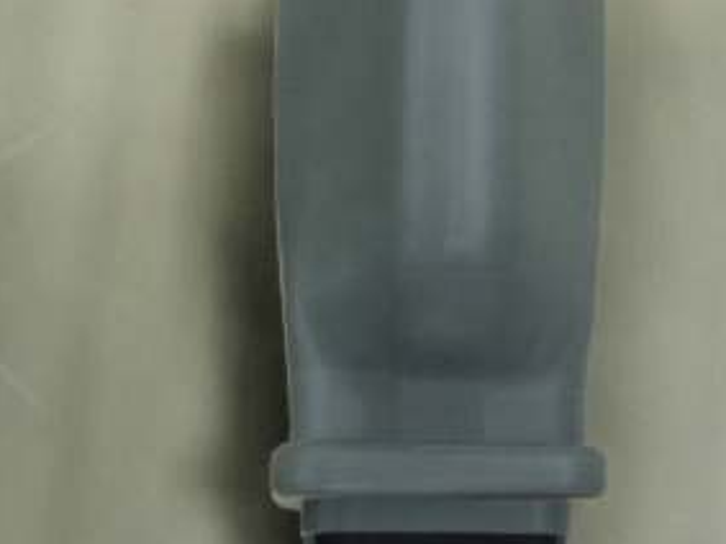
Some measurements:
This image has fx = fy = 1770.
Seen from the camera, the gray plug near x=380, y=137 lies at a depth of 4.3 inches.
From the gray plug near x=380, y=137 to the point at x=103, y=32 it is 1.3 inches.
The scene depth at the point at x=103, y=32 is 5.2 inches.
Straight-line distance, the point at x=691, y=476 to the point at x=498, y=214: 1.3 inches.
